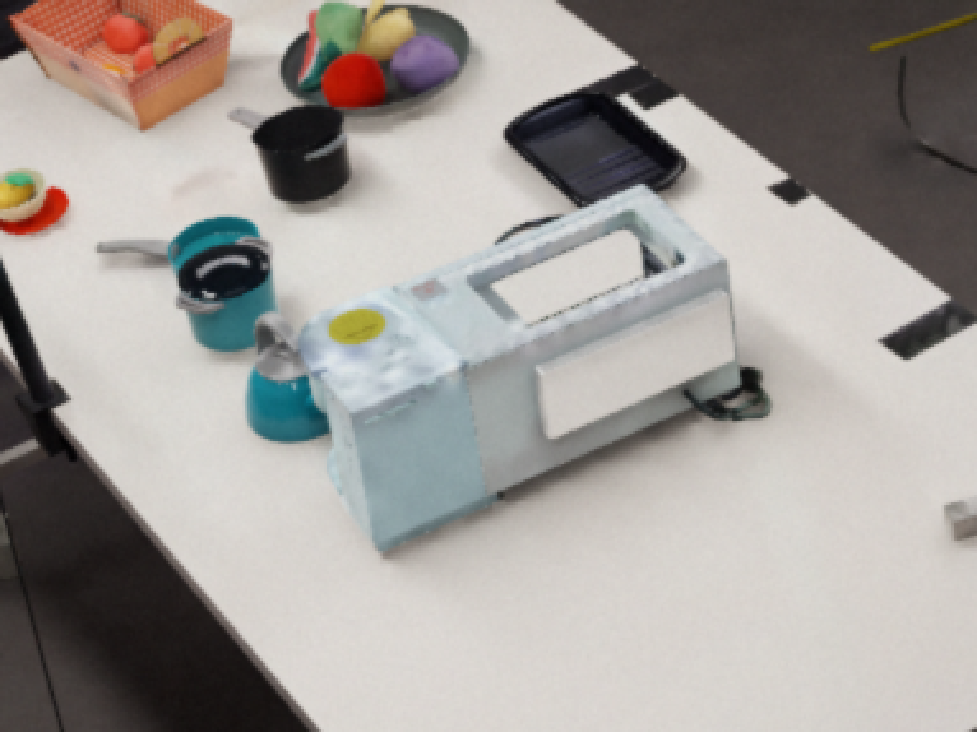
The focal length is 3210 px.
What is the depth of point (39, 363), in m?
3.69
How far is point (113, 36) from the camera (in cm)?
427.9
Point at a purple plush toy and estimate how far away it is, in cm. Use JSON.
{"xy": [424, 75], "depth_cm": 407.6}
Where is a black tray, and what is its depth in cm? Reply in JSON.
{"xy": [575, 128], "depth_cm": 400.8}
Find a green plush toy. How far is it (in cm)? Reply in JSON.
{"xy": [337, 31], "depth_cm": 409.1}
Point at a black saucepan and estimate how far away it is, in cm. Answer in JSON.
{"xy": [297, 177], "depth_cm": 392.2}
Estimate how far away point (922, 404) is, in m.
3.50
